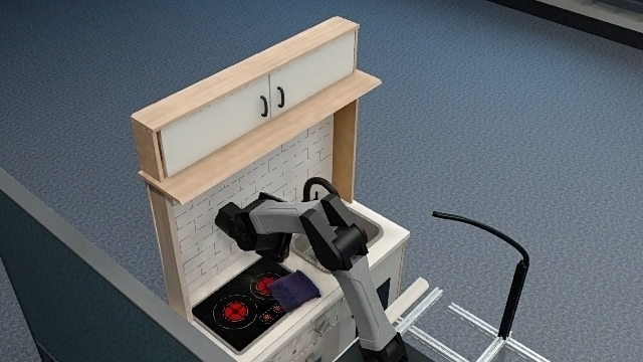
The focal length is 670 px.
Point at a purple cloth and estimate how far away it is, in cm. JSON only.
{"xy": [284, 287], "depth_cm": 165.6}
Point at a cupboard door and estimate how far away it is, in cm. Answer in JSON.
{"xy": [289, 94], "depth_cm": 150.7}
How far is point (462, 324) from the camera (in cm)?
237.9
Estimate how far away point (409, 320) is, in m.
1.575
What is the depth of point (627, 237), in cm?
274.2
